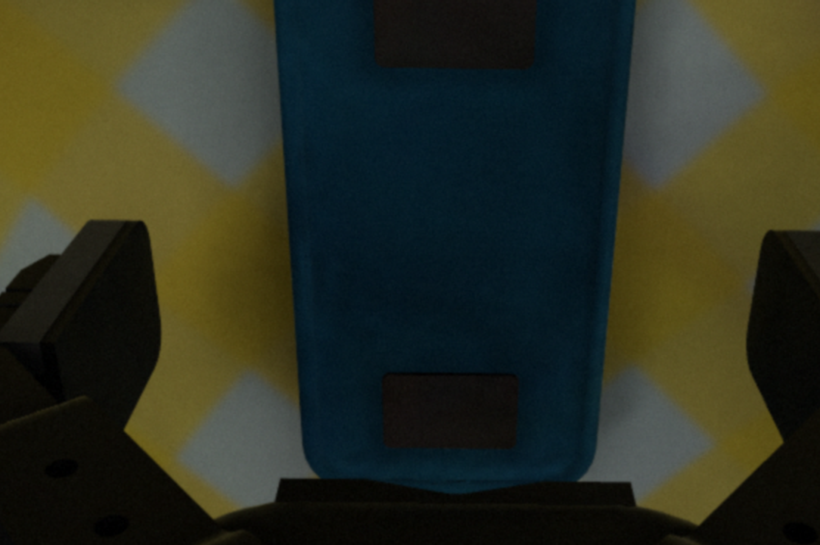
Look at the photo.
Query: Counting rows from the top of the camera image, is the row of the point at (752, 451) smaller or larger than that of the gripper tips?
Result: larger
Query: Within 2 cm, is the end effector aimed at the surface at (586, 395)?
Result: no
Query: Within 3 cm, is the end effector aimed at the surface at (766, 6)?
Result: no
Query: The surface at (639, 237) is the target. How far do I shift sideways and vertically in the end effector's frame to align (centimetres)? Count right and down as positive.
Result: +3.5, +1.5
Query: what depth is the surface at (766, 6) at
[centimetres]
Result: 18.2
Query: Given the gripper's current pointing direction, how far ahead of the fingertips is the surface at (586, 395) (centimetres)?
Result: 2.1
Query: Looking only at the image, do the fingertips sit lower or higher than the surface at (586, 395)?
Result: higher
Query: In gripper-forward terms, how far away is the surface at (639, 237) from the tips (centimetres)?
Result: 4.4
